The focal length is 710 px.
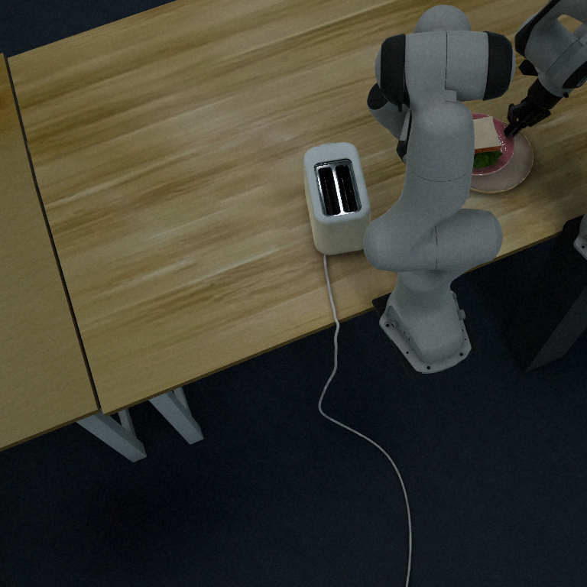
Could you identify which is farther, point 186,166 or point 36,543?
point 36,543

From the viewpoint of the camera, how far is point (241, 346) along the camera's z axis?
1690 millimetres

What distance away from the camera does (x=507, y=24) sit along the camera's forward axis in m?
2.035

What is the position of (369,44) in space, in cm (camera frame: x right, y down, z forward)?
(21.7, -71.1, 204.2)

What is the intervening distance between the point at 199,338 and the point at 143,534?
2.891ft

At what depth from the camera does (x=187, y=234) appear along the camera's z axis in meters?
1.828

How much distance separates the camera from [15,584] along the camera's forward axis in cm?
221.3

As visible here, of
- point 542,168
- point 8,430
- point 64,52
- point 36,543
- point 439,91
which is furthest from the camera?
point 36,543

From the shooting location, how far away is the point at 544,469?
2238mm

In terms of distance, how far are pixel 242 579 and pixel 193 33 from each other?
5.398 feet

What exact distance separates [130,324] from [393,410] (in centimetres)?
100.0

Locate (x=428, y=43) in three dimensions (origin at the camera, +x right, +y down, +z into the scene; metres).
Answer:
(0.209, -0.387, 1.106)

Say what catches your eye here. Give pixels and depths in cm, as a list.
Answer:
- white toaster (334, 223): 163.5 cm

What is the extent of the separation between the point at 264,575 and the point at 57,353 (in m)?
0.971

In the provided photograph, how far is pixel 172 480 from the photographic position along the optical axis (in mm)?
2310

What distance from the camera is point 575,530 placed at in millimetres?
2158

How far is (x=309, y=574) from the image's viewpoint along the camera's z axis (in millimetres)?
2163

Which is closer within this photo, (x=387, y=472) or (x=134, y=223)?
(x=134, y=223)
